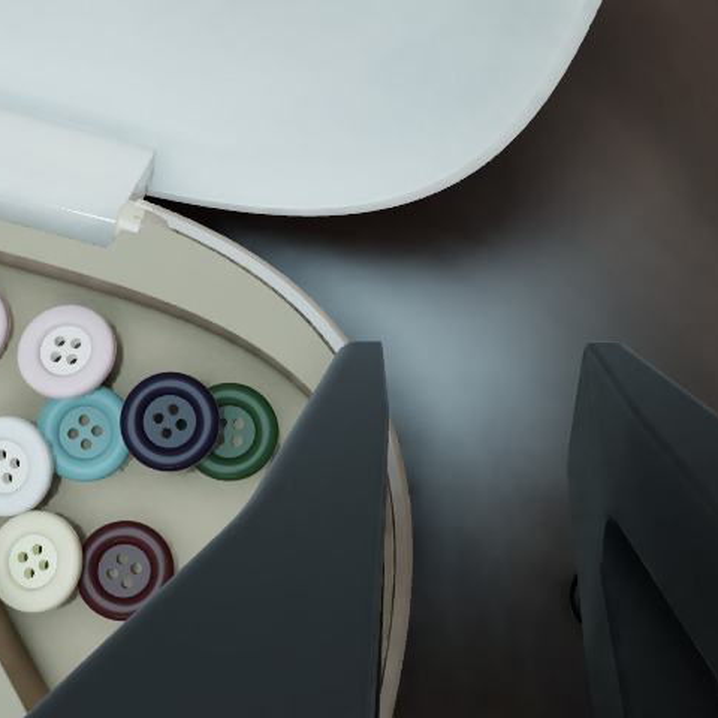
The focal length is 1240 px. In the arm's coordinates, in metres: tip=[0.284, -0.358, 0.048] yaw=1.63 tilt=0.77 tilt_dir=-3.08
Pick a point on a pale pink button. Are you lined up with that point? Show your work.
Pale pink button: pixel (87, 326)
Going straight down, the gripper lands at: (424, 435)
Offset right in the picture ≈ -0.040 m
Offset up in the picture ≈ 0.010 m
Picture right, in the arm's axes = (cos(yaw), sin(yaw)) = (cos(1.63), sin(1.63)) = (-0.059, 0.998)
Picture up, in the arm's axes = (-sin(yaw), cos(yaw)) = (-0.998, -0.059)
Move = offset right * picture right + offset up * picture up = -0.040 * (-0.059, 0.998) + 0.010 * (-0.998, -0.059) = (-0.008, -0.041) m
Target = tip + move = (0.284, -0.358) + (-0.008, -0.041) = (0.276, -0.399) m
Length of the move = sqrt((-0.008)^2 + (-0.041)^2) = 0.042 m
Lined up (within 0.02 m)? 0.042 >= 0.02, so no
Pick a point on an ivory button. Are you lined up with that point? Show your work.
Ivory button: pixel (57, 576)
Going straight down, the gripper lands at: (424, 435)
Offset right in the picture ≈ -0.043 m
Offset up in the picture ≈ -0.016 m
Picture right, in the arm's axes = (cos(yaw), sin(yaw)) = (cos(1.63), sin(1.63)) = (-0.059, 0.998)
Picture up, in the arm's axes = (-sin(yaw), cos(yaw)) = (-0.998, -0.059)
Move = offset right * picture right + offset up * picture up = -0.043 * (-0.059, 0.998) + (-0.016) * (-0.998, -0.059) = (0.019, -0.042) m
Target = tip + move = (0.284, -0.358) + (0.019, -0.042) = (0.303, -0.400) m
Length of the move = sqrt(0.019^2 + (-0.042)^2) = 0.046 m
Lined up (within 0.02 m)? 0.046 >= 0.02, so no
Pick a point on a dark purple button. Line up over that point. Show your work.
Dark purple button: pixel (195, 395)
Going straight down, the gripper lands at: (424, 435)
Offset right in the picture ≈ -0.028 m
Offset up in the picture ≈ 0.003 m
Picture right, in the arm's axes = (cos(yaw), sin(yaw)) = (cos(1.63), sin(1.63)) = (-0.059, 0.998)
Picture up, in the arm's axes = (-sin(yaw), cos(yaw)) = (-0.998, -0.059)
Move = offset right * picture right + offset up * picture up = -0.028 * (-0.059, 0.998) + 0.003 * (-0.998, -0.059) = (-0.001, -0.028) m
Target = tip + move = (0.284, -0.358) + (-0.001, -0.028) = (0.283, -0.386) m
Length of the move = sqrt((-0.001)^2 + (-0.028)^2) = 0.028 m
Already lined up (within 0.02 m)? 0.028 >= 0.02, so no
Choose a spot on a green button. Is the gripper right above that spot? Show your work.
Green button: pixel (262, 431)
Going straight down, the gripper lands at: (424, 435)
Offset right in the picture ≈ -0.021 m
Offset up in the picture ≈ -0.001 m
Picture right, in the arm's axes = (cos(yaw), sin(yaw)) = (cos(1.63), sin(1.63)) = (-0.059, 0.998)
Picture up, in the arm's axes = (-sin(yaw), cos(yaw)) = (-0.998, -0.059)
Move = offset right * picture right + offset up * picture up = -0.021 * (-0.059, 0.998) + (-0.001) * (-0.998, -0.059) = (0.002, -0.021) m
Target = tip + move = (0.284, -0.358) + (0.002, -0.021) = (0.286, -0.379) m
Length of the move = sqrt(0.002^2 + (-0.021)^2) = 0.021 m
Lined up (within 0.02 m)? 0.021 >= 0.02, so no
